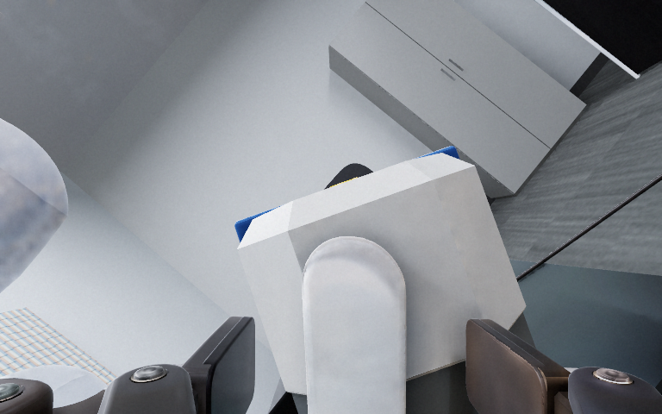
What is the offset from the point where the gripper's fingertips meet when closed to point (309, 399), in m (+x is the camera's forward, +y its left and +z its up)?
(0.003, 0.015, -0.017)

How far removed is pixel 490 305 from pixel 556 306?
10.48 inches

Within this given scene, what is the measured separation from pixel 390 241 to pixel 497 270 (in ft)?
0.14

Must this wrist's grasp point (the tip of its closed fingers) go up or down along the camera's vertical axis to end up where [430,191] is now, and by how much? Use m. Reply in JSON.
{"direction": "up", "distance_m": 0.044}

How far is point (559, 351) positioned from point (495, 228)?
0.22m

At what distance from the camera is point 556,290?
35.2 centimetres

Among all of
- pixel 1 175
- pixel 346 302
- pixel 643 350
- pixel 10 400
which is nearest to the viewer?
pixel 10 400

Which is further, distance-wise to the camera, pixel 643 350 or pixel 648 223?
pixel 648 223

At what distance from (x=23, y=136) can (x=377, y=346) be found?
24.0cm

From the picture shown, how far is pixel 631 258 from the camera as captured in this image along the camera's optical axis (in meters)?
1.44

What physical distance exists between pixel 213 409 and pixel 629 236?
1.91 meters

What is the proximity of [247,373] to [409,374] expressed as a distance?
5.1cm

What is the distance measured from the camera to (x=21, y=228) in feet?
0.69

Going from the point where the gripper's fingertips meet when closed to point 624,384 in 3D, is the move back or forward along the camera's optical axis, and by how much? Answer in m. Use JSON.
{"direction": "back", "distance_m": 0.049}

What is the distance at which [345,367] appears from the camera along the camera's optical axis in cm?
10.8

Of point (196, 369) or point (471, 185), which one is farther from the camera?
point (471, 185)

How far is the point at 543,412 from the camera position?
0.07 m

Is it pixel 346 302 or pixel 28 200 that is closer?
pixel 346 302

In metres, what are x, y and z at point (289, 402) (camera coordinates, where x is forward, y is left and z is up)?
(0.799, 0.088, -0.413)

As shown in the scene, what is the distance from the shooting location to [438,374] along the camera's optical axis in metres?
0.12

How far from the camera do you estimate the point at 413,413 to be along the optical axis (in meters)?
0.12

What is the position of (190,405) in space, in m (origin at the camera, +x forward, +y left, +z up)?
(0.051, 0.019, -0.027)

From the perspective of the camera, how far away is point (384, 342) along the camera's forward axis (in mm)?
107

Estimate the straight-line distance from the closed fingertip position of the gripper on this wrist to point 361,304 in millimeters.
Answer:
12

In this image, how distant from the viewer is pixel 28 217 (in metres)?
0.21

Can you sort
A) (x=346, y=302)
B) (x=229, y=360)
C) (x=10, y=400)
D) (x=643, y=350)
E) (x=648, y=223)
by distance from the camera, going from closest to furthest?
1. (x=10, y=400)
2. (x=229, y=360)
3. (x=346, y=302)
4. (x=643, y=350)
5. (x=648, y=223)

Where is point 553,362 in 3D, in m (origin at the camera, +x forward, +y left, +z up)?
(0.072, -0.042, -0.030)
